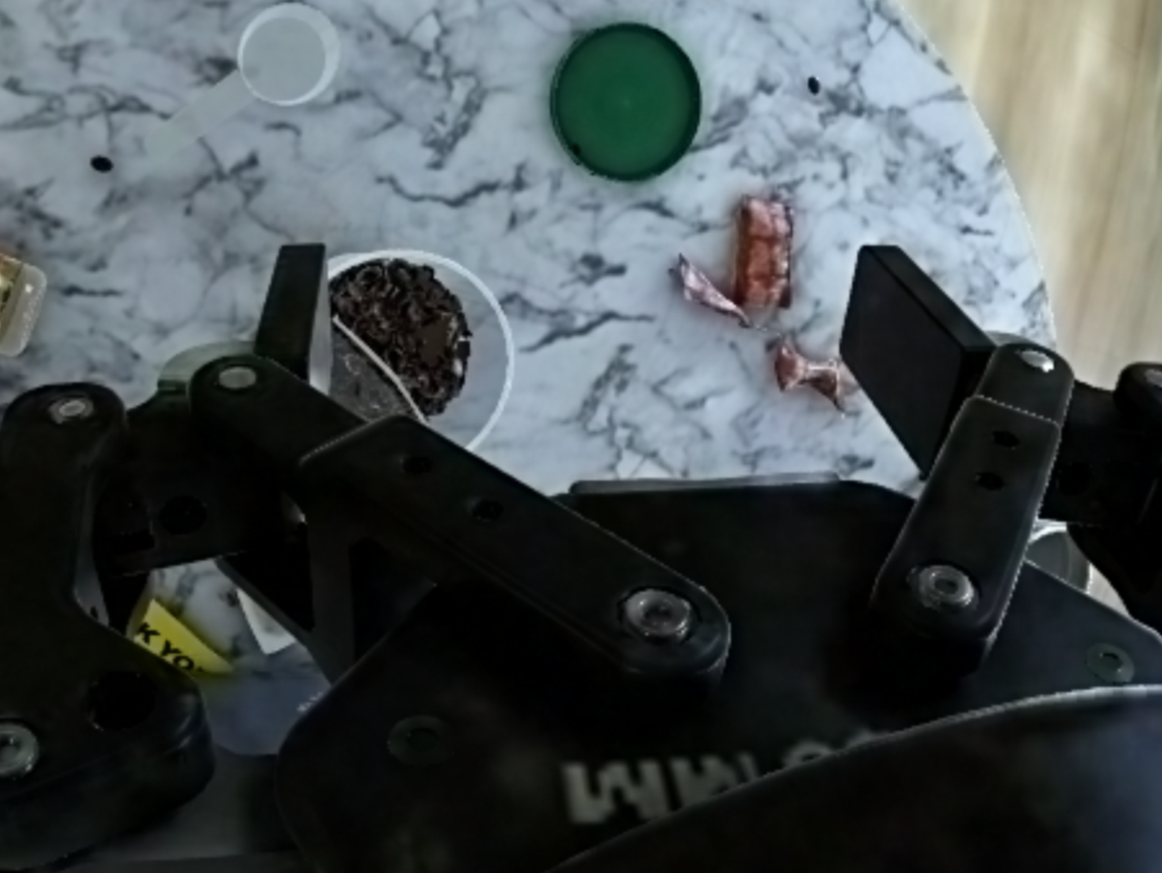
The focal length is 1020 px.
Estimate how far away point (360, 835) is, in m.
0.06
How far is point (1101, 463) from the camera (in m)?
0.12
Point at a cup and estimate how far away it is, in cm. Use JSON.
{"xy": [484, 321], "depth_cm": 43.6}
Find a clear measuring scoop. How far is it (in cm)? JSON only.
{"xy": [295, 45], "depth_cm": 49.3}
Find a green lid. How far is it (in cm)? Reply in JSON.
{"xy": [626, 65], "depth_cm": 52.8}
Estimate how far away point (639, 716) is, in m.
0.07
